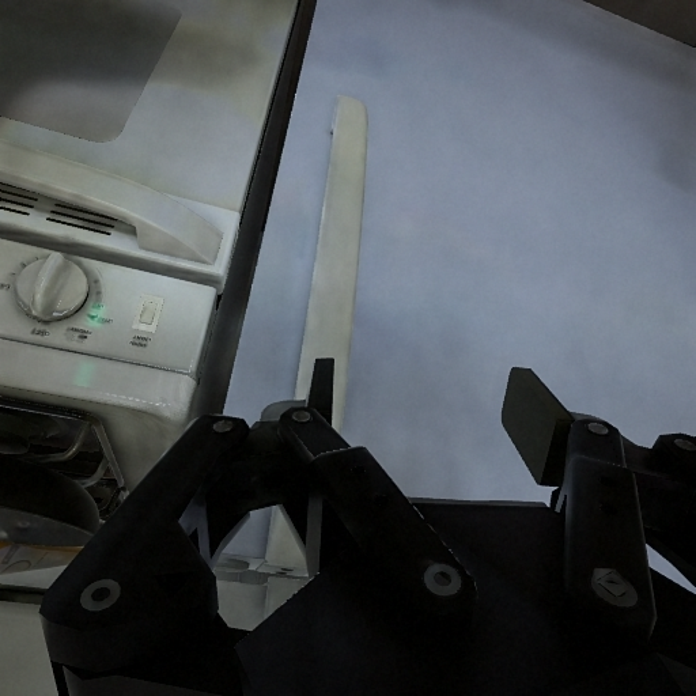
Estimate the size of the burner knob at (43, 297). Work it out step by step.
Physical size ≈ 5.2 cm
Edge pixels: (26, 315), (76, 265)
Size in the image = √((76 − 26)² + (315 − 265)²) = 71 px
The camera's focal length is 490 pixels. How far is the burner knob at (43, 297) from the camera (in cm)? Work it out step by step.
Depth = focal length × physical size ÷ size in the image = 490 × 5.2 ÷ 71 = 35.9 cm
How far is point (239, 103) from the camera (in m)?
0.547
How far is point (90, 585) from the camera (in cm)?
7.1
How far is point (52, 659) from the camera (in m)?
0.068
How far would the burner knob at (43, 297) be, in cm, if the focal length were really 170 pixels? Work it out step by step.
Depth = focal length × physical size ÷ size in the image = 170 × 5.2 ÷ 71 = 12.5 cm
